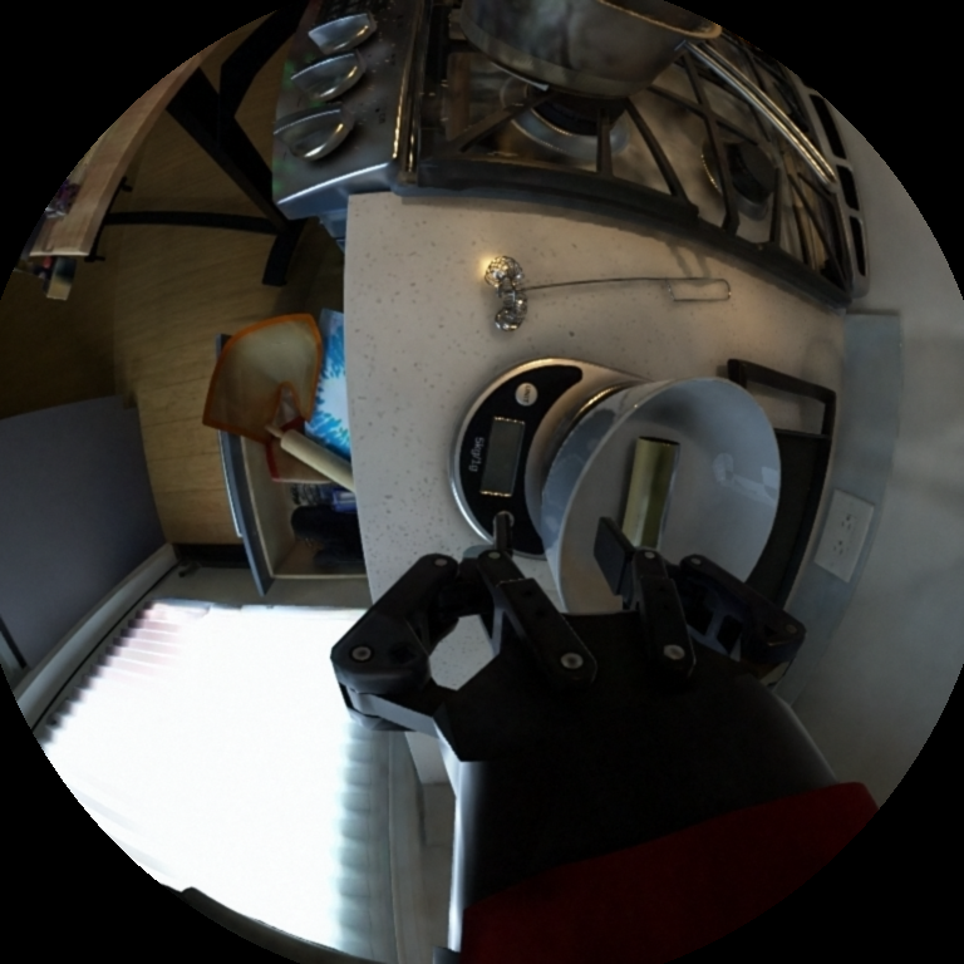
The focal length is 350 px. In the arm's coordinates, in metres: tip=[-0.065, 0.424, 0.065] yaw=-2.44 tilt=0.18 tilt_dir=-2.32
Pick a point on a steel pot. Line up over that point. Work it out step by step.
Steel pot: at (569, 89)
Going straight down, the gripper lands at: (512, 484)
Offset right in the image ≈ 0.024 m
Offset up in the image ≈ 0.295 m
Image right, in the arm's axes = (cos(yaw), sin(yaw)) = (cos(-2.44), sin(-2.44)) = (-0.764, -0.645)
Image up, in the arm's axes = (-sin(yaw), cos(yaw)) = (0.645, -0.764)
Move = offset right · image right + offset up · image up = 0.024 · (-0.764, -0.645) + 0.295 · (0.645, -0.764) = (0.172, -0.241) m
Goal = tip + move = (-0.065, 0.424) + (0.172, -0.241) = (0.107, 0.183) m
Distance to move = √(0.172² + (-0.241)²) = 0.296 m
Lined up before moving (within 0.02 m)? 0.296 ≥ 0.02, so no
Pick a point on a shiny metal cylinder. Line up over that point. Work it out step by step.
Shiny metal cylinder: at (637, 527)
Going straight down, the gripper lands at: (512, 484)
Offset right in the image ≈ 0.076 m
Offset up in the image ≈ -0.017 m
Image right, in the arm's axes = (cos(yaw), sin(yaw)) = (cos(-2.44), sin(-2.44)) = (-0.764, -0.645)
Image up, in the arm's axes = (-sin(yaw), cos(yaw)) = (0.645, -0.764)
Move = offset right · image right + offset up · image up = 0.076 · (-0.764, -0.645) + (-0.017) · (0.645, -0.764) = (-0.069, -0.036) m
Goal = tip + move = (-0.065, 0.424) + (-0.069, -0.036) = (-0.134, 0.388) m
Distance to move = √((-0.069)² + (-0.036)²) = 0.078 m
Lined up before moving (within 0.02 m)? 0.078 ≥ 0.02, so no
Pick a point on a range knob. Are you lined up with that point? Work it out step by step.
Range knob: at (301, 122)
Going straight down, the gripper lands at: (512, 484)
Offset right in the image ≈ -0.155 m
Offset up in the image ≈ 0.262 m
Image right, in the arm's axes = (cos(yaw), sin(yaw)) = (cos(-2.44), sin(-2.44)) = (-0.764, -0.645)
Image up, in the arm's axes = (-sin(yaw), cos(yaw)) = (0.645, -0.764)
Move = offset right · image right + offset up · image up = -0.155 · (-0.764, -0.645) + 0.262 · (0.645, -0.764) = (0.287, -0.100) m
Goal = tip + move = (-0.065, 0.424) + (0.287, -0.100) = (0.222, 0.324) m
Distance to move = √(0.287² + (-0.100)²) = 0.304 m
Lined up (within 0.02 m)? 0.304 ≥ 0.02, so no
